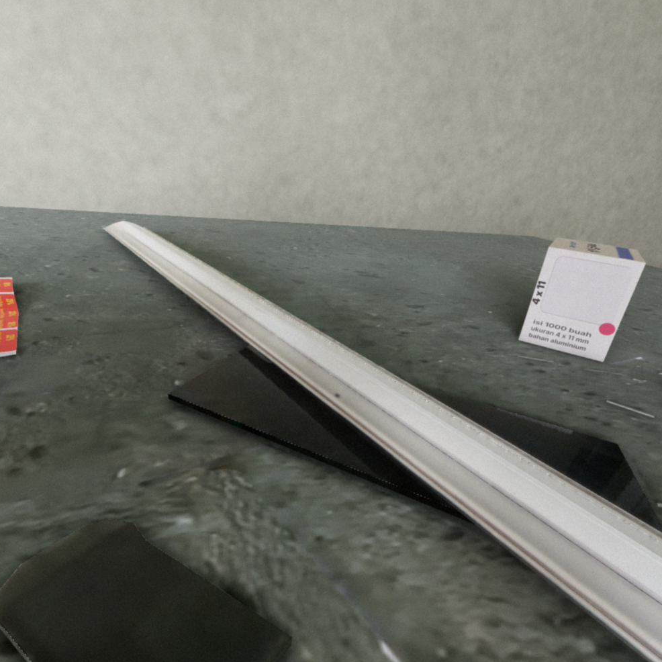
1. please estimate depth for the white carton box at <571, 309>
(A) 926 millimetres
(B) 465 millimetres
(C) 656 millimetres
B
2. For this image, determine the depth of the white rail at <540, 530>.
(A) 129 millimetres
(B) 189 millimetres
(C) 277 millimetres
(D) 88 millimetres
B
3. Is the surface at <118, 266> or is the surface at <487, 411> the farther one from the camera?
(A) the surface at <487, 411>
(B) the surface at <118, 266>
B
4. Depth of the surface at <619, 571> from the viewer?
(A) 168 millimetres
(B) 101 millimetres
A
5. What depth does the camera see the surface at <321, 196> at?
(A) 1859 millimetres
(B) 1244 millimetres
B
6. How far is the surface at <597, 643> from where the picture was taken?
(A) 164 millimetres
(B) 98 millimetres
A
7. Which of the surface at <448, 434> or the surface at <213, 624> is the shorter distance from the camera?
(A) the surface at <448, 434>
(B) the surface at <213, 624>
B
